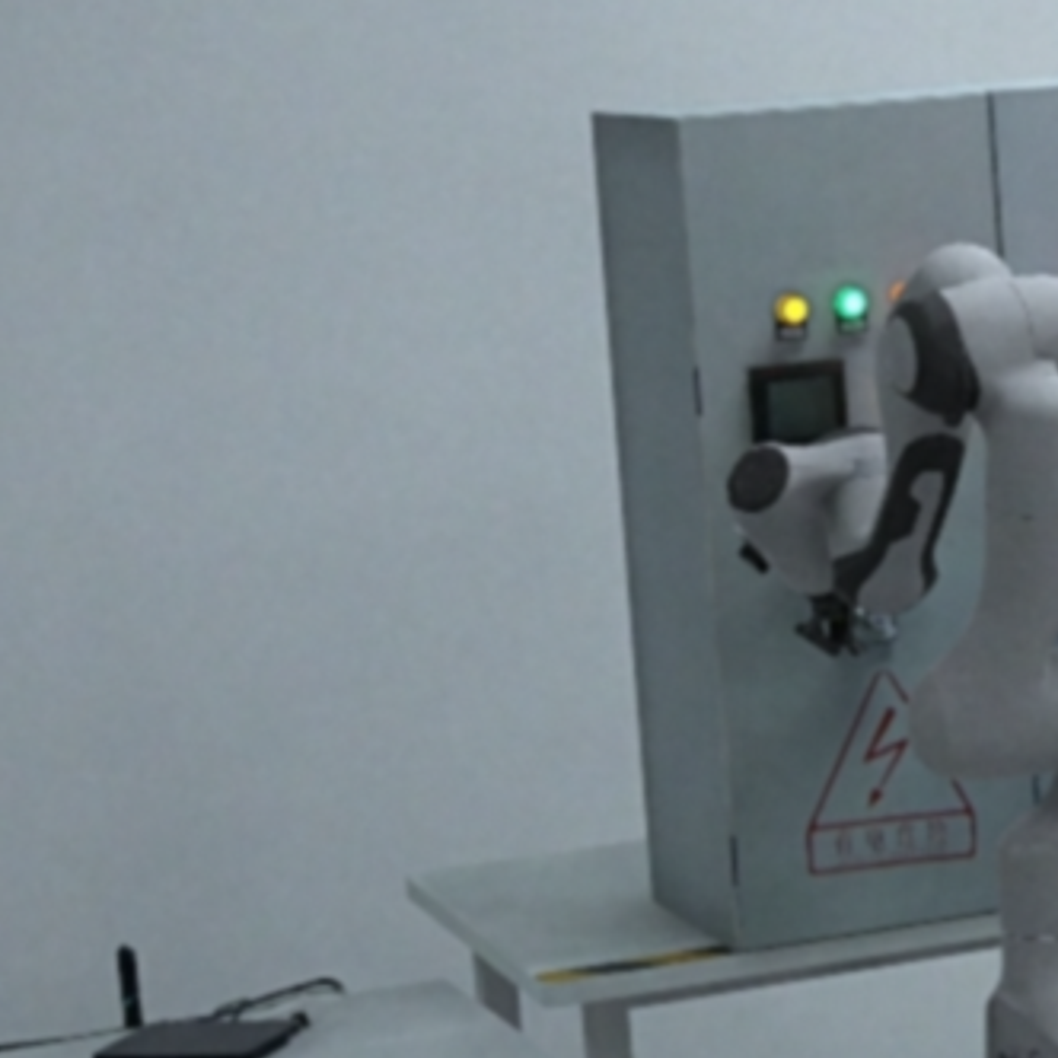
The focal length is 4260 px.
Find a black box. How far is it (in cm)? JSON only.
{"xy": [237, 1037], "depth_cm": 421.7}
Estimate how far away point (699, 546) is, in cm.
429.7
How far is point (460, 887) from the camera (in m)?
4.72
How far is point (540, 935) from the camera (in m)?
4.46
